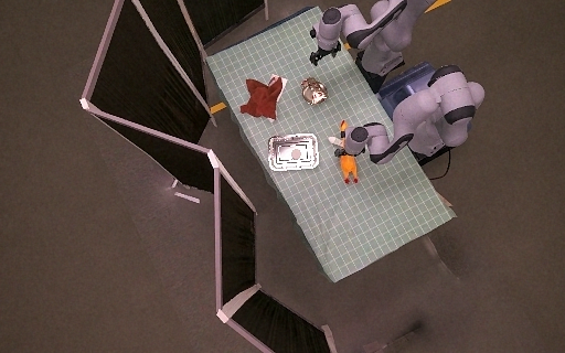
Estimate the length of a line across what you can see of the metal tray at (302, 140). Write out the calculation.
Actual size ≈ 25.6 cm
Edges: (268, 154), (317, 150)
Size in the image = √((317 - 268)² + (154 - 150)²) = 49 px
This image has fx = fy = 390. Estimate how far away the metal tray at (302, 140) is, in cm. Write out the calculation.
Depth = focal length × actual size / size in the image = 390 × 25.6 / 49 = 203.8 cm
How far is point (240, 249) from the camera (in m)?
1.72
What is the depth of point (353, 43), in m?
1.52
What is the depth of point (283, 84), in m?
2.10
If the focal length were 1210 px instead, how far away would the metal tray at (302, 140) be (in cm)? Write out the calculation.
Depth = focal length × actual size / size in the image = 1210 × 25.6 / 49 = 632.2 cm
